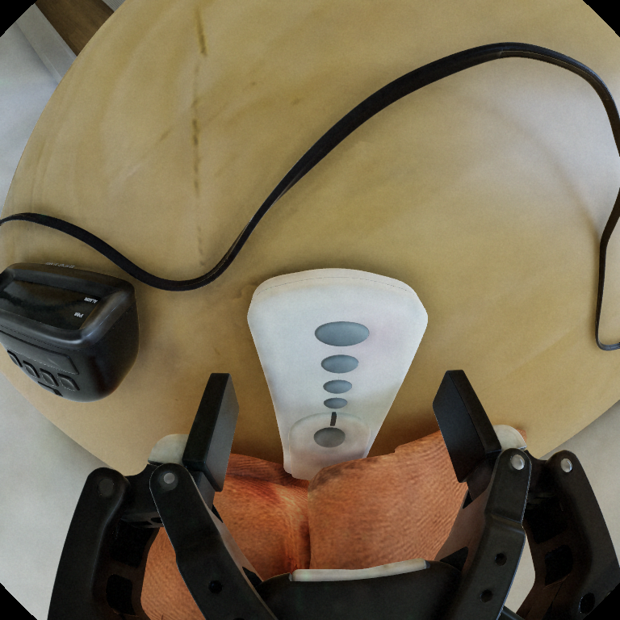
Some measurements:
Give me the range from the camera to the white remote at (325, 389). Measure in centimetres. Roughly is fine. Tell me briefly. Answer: 10 centimetres from the camera.
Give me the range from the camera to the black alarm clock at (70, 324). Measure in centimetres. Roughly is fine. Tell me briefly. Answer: 8 centimetres from the camera.
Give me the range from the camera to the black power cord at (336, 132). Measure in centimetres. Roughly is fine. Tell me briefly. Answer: 6 centimetres from the camera.
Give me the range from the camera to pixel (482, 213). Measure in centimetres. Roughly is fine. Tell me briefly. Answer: 9 centimetres from the camera.
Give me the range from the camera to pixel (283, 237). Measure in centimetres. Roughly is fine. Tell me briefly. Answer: 10 centimetres from the camera.
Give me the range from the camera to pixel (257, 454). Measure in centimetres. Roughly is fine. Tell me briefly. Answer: 18 centimetres from the camera.
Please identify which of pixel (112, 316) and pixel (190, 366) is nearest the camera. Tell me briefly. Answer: Pixel (112, 316), I think.
